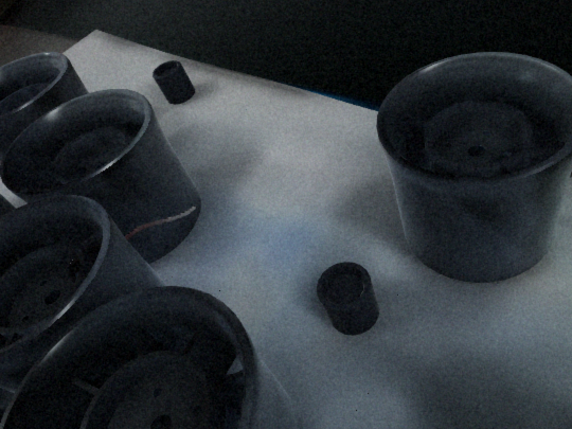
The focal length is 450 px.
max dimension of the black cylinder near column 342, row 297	1 inch
